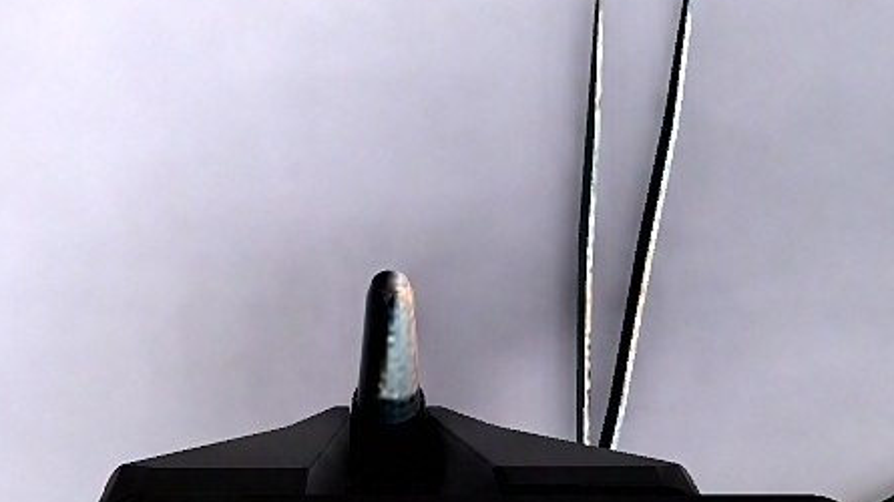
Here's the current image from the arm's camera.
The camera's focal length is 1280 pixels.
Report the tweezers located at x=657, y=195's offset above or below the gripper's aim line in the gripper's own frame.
3.8 cm up

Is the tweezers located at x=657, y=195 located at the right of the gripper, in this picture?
yes

